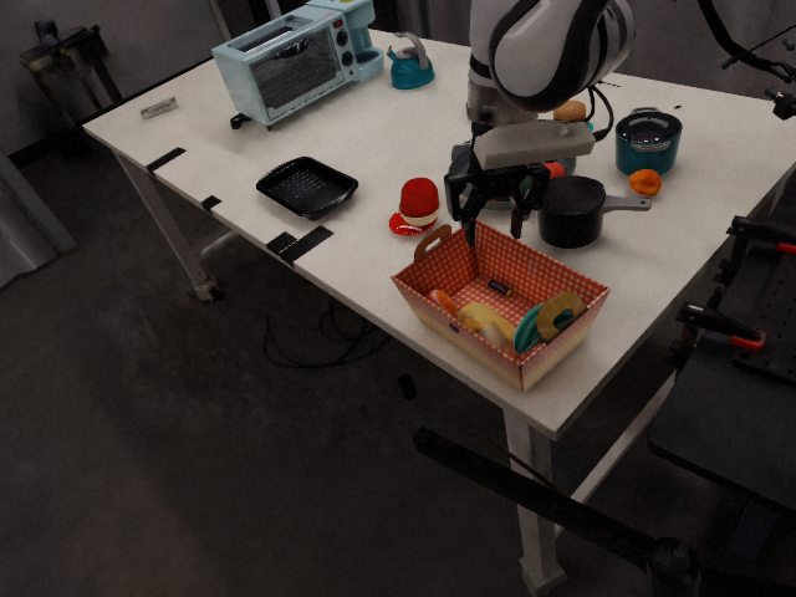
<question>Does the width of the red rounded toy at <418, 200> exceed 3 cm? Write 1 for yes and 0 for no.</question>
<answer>1</answer>
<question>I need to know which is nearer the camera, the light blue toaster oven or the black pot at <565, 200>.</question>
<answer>the black pot</answer>
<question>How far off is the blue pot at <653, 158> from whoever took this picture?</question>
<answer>104.3 cm</answer>
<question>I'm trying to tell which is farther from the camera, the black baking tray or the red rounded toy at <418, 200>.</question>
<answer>the black baking tray</answer>
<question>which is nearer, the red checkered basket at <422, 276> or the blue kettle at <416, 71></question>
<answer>the red checkered basket</answer>
